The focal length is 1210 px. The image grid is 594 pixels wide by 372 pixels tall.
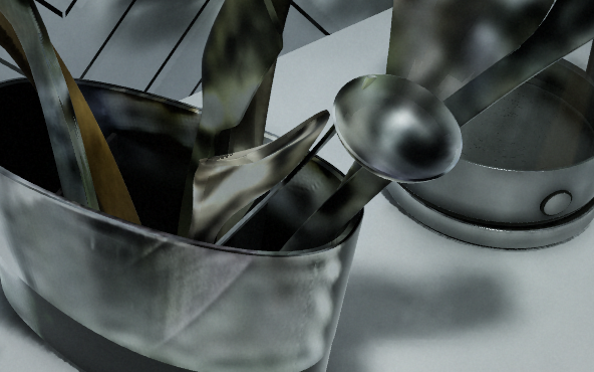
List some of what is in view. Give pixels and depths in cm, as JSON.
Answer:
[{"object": "utensil", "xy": [251, 181], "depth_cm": 56.1}, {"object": "turner", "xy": [234, 37], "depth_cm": 60.7}, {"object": "small steel ladle", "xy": [382, 139], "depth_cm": 54.6}]

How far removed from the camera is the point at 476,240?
78.6 centimetres

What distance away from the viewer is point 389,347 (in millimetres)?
712

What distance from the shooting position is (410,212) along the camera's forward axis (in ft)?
2.640

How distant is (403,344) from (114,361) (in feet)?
0.572

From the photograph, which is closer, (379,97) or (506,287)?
(379,97)

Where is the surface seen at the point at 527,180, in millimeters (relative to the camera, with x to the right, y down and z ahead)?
(142, -3, 751)

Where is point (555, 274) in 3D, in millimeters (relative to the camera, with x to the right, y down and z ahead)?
(165, 57, 775)

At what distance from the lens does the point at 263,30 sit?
0.584 meters

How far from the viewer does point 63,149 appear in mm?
623

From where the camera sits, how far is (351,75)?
3.082 feet

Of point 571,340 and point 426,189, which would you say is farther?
point 426,189

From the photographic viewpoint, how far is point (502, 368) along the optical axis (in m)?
0.706

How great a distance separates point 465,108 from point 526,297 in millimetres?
242

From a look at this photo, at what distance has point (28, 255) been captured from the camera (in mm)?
640

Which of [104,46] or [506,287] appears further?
[104,46]

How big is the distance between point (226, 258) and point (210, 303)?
0.105 ft
